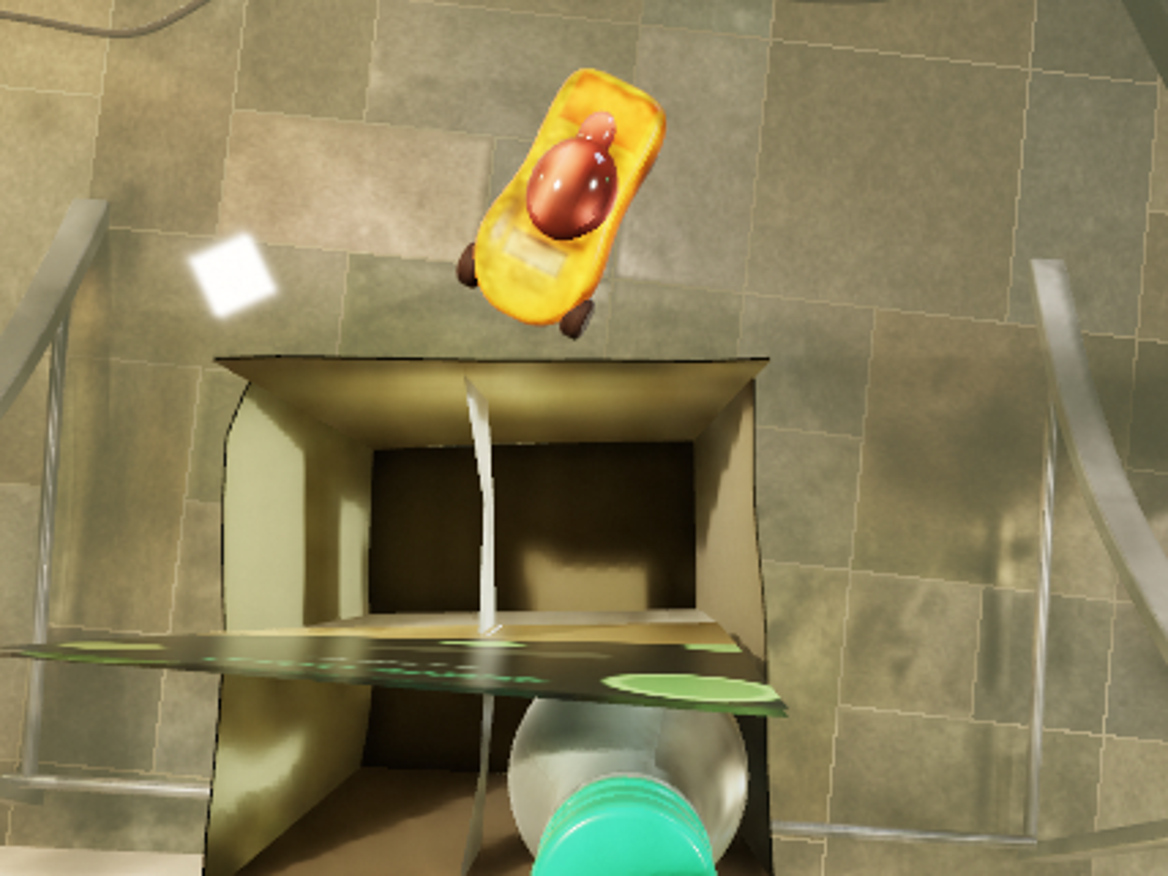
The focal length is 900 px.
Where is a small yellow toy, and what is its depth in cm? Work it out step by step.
Pixel: (604, 162)
Endpoints: (511, 316), (627, 84)
Size in pixels = sqrt((627 - 511)^2 + (316 - 84)^2) = 259 px
True size: about 7.8 cm
Depth = focal length * true size / size in pixels = 900 * 7.8 / 259 = 27.1 cm
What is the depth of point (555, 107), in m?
0.272
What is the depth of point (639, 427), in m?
0.257
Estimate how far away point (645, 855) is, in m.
0.118
